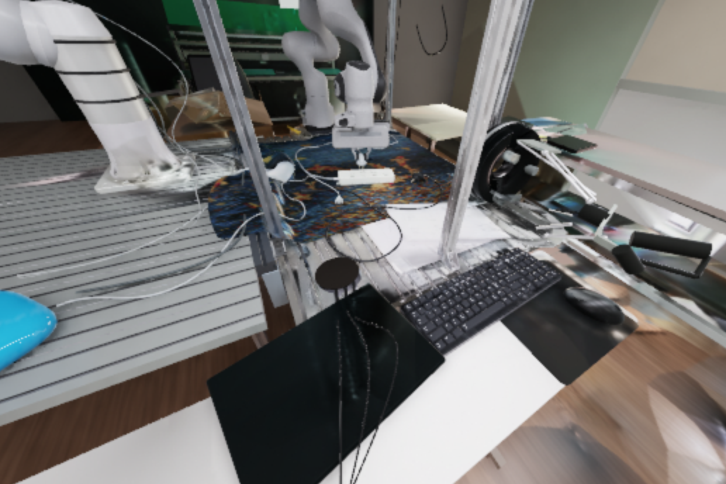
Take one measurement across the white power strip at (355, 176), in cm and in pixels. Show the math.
Physical size ≈ 22.4 cm
Opposite edges: (333, 178), (393, 175)
Apparent size = √((393 − 333)² + (178 − 175)²) = 60 px
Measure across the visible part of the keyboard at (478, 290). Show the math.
Physical size ≈ 13.2 cm
Opposite edges: (466, 271), (499, 320)
Apparent size = √((499 − 466)² + (320 − 271)²) = 59 px
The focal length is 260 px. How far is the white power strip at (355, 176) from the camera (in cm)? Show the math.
Depth = focal length × physical size ÷ apparent size = 260 × 22.4 ÷ 60 = 97.1 cm
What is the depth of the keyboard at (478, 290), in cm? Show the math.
Depth = focal length × physical size ÷ apparent size = 260 × 13.2 ÷ 59 = 58.2 cm
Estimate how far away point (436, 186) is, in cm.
99.1
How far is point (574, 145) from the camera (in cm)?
140.7
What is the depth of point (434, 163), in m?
1.165
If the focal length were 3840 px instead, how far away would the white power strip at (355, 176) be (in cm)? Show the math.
Depth = focal length × physical size ÷ apparent size = 3840 × 22.4 ÷ 60 = 1433.6 cm
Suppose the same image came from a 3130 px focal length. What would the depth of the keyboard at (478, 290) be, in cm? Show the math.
Depth = focal length × physical size ÷ apparent size = 3130 × 13.2 ÷ 59 = 700.3 cm
